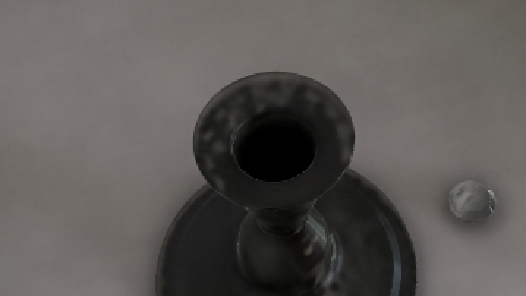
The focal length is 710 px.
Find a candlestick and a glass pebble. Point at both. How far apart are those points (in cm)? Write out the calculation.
Candlestick: pixel (289, 217), depth ≈ 19.8 cm
Glass pebble: pixel (472, 201), depth ≈ 26.6 cm
Difference in the image plane ≈ 6.7 cm
Depth difference = 26.6 - 19.8 = 6.8 cm
Total distance = sqrt(difference in the image plane^2 + depth difference^2) = sqrt(6.7^2 + 6.8^2) = 9.5 cm
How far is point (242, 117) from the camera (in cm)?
19.0
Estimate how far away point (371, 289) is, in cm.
24.9
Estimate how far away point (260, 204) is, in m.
0.174
